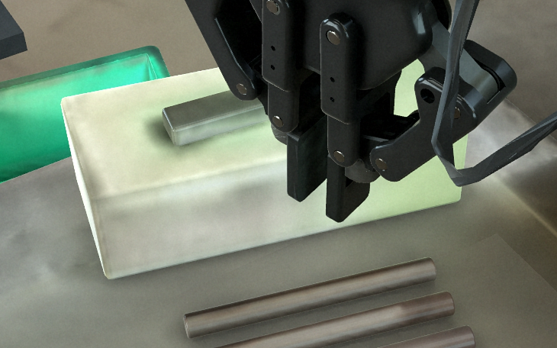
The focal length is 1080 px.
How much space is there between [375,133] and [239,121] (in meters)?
0.148

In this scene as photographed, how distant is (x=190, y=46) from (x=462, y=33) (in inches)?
62.03

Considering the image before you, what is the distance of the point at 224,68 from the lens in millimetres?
413

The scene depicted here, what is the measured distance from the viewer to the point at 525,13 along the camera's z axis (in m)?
1.928

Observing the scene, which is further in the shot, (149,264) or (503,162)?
(149,264)

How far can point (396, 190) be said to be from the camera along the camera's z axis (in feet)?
1.821

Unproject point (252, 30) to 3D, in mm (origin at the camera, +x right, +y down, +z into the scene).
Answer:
(-10, -56, 422)

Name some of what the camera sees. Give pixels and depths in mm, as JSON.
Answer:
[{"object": "metal shaft", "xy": [294, 342], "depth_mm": 498}]

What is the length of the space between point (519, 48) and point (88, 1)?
78.3 centimetres

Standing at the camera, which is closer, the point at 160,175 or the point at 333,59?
the point at 333,59

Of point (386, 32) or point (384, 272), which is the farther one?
point (384, 272)

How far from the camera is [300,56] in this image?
1.258 feet

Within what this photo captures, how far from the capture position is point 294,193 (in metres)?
0.437

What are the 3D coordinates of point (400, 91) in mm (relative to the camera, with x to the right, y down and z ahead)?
(62, -42, 551)

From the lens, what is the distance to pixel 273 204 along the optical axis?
0.537 m

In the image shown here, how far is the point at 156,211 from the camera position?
1.700 feet

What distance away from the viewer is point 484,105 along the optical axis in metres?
0.344

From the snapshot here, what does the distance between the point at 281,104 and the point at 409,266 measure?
15.7 centimetres
